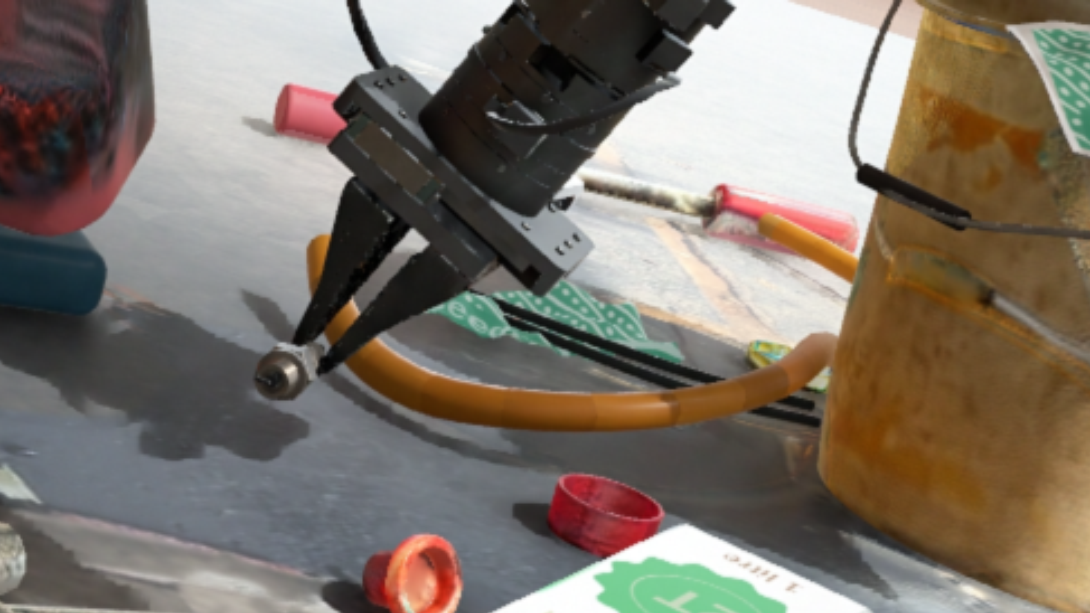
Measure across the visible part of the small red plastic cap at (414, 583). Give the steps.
True size: about 3.3 cm
Edge pixels: (362, 583), (460, 583)
Size in the image = 460 - 362 = 98 px
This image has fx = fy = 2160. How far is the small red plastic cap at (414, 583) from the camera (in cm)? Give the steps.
Depth = focal length * true size / size in the image = 2160 * 3.3 / 98 = 72.7 cm
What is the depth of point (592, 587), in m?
0.63
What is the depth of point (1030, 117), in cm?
88.5
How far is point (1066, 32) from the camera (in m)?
0.84
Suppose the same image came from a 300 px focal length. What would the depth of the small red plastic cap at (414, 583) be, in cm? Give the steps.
Depth = focal length * true size / size in the image = 300 * 3.3 / 98 = 10.1 cm
